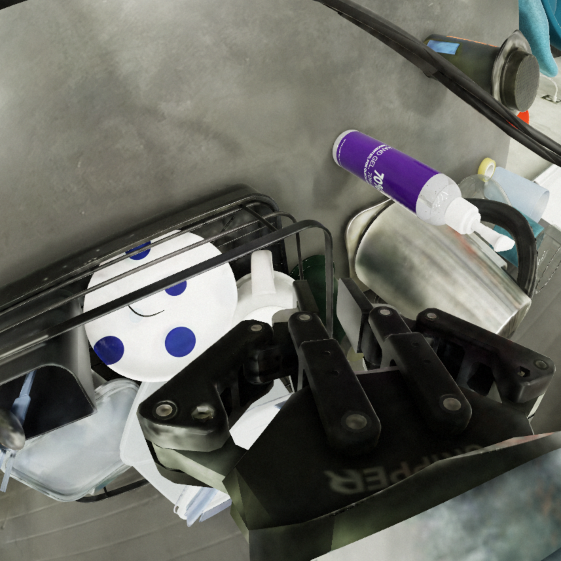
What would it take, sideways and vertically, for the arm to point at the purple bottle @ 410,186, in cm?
right 10.3, up 4.4
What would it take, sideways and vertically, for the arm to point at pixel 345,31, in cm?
right 6.0, up 19.8
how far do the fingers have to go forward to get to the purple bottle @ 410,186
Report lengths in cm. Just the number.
12.0
